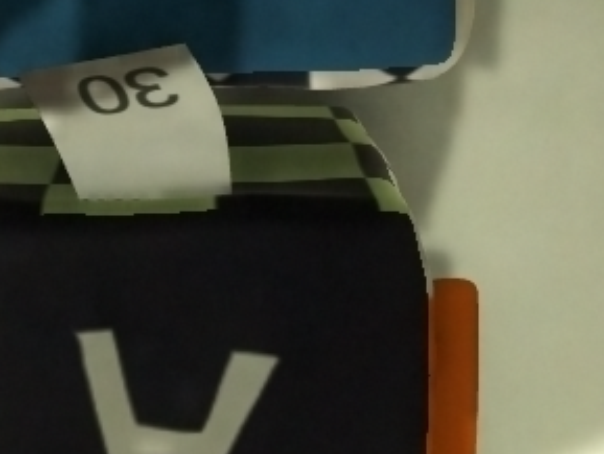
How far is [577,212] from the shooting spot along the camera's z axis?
0.261 m

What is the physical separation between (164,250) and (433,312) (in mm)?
39

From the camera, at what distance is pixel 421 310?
6.98 inches

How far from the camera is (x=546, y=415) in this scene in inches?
10.72

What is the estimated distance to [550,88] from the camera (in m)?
0.254

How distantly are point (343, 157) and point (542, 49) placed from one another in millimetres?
70

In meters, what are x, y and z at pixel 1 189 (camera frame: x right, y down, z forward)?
(-0.042, -0.005, 0.177)

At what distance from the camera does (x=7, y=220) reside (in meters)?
0.169

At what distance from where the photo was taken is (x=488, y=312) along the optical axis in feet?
0.869

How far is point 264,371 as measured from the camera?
17.6cm

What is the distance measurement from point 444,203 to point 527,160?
0.060 ft

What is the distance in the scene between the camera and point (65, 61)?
0.161 m

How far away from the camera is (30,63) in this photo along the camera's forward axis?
0.161 meters

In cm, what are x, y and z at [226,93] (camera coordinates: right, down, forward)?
(-1.5, -2.6, 24.8)

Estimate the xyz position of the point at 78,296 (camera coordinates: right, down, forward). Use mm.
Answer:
(-30, 9, 170)

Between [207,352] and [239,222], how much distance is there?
0.019m
